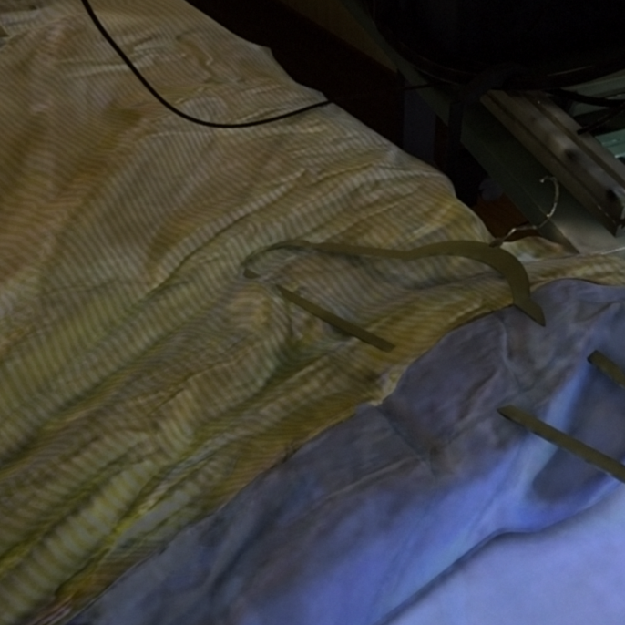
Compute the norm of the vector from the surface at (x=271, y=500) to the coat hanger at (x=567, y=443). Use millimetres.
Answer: ~186 millimeters
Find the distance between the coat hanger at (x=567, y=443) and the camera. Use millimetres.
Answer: ~419 millimeters
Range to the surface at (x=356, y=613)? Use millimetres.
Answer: ~426 millimeters
